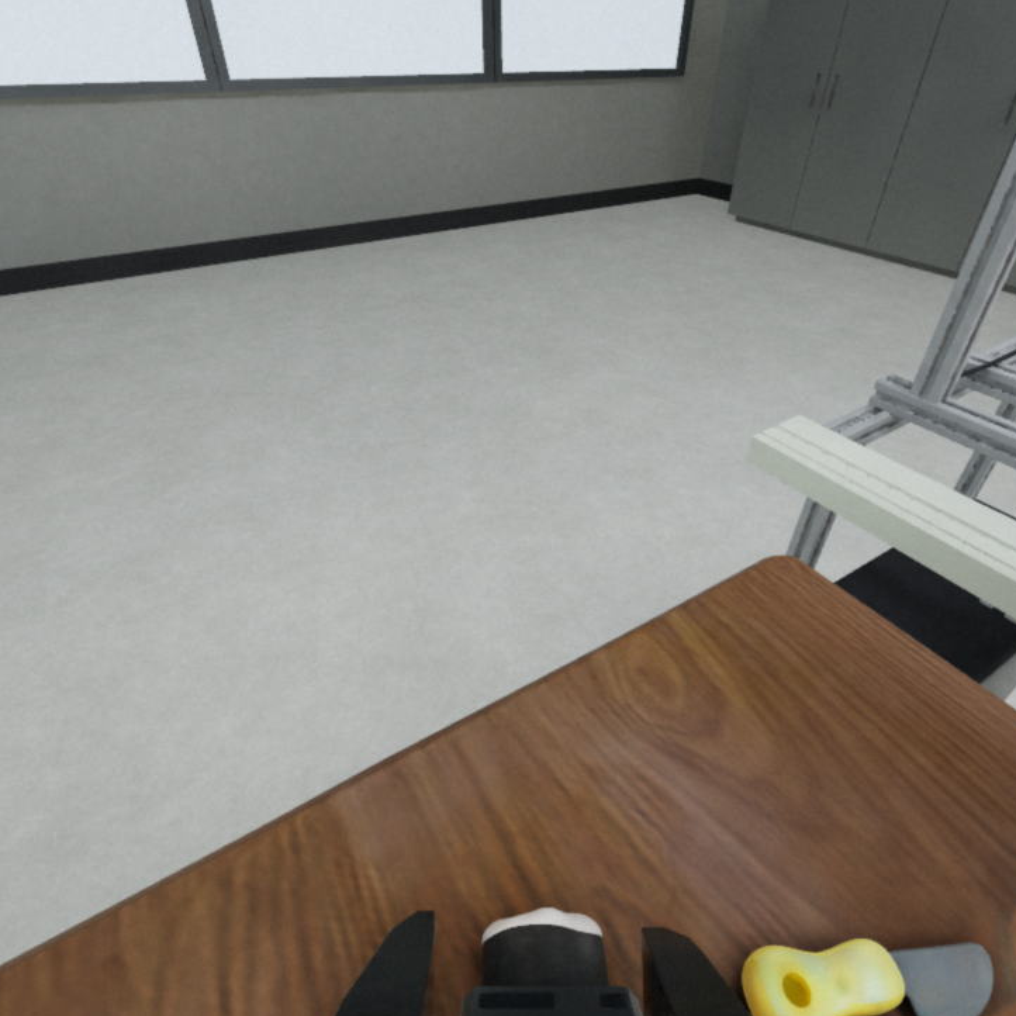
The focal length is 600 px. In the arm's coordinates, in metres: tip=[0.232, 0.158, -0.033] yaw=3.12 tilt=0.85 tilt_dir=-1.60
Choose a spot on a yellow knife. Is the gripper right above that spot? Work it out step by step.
Yellow knife: pixel (788, 989)
Going straight down, the gripper lands at: (537, 977)
Error right in the image ≈ 0.077 m
Error up in the image ≈ 0.002 m
Image right, in the arm's axes = (cos(yaw), sin(yaw)) = (cos(3.12), sin(3.12)) = (-1.000, 0.022)
Image up, in the arm's axes = (-sin(yaw), cos(yaw)) = (-0.022, -1.000)
Move = error right × image right + error up × image up = 0.077 × (-1.000, 0.022) + 0.002 × (-0.022, -1.000) = (-0.077, 0.000) m
Target = tip + move = (0.232, 0.158) + (-0.077, 0.000) = (0.155, 0.158) m
Length of the move = √((-0.077)² + 0.000²) = 0.077 m
Lined up (within 0.02 m)? 0.077 ≥ 0.02, so no
